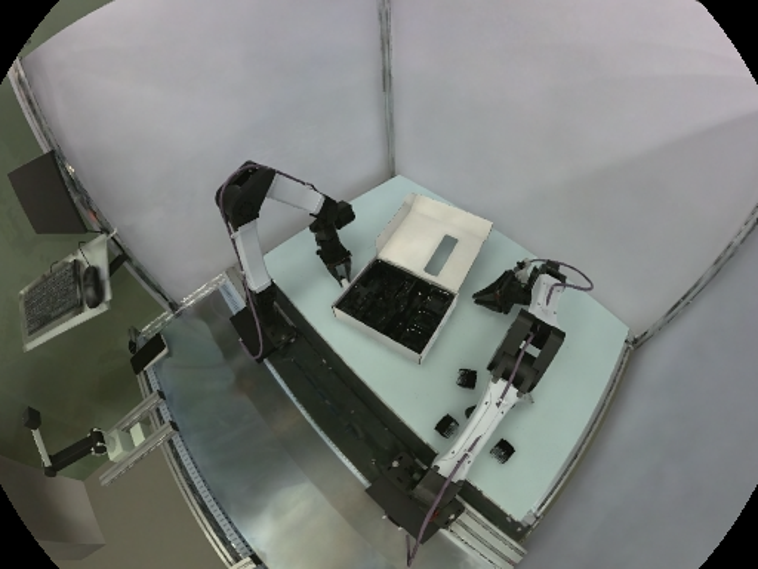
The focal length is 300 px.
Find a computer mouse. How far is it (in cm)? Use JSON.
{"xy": [94, 288], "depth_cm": 45.8}
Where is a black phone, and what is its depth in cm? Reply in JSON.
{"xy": [147, 354], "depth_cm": 70.6}
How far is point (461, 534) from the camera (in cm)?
46.7
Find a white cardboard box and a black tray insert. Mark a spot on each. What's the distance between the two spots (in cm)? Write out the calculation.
White cardboard box: pixel (446, 257), depth ≈ 83.9 cm
Black tray insert: pixel (416, 329), depth ≈ 74.1 cm
Offset across the image ≈ 21.8 cm
Depth offset = 83.9 - 74.1 = 9.8 cm
Total distance = √(offset across the image² + depth offset²) = √(21.8² + 9.8²) = 23.9 cm
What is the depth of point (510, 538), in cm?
44.2
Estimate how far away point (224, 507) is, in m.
0.505
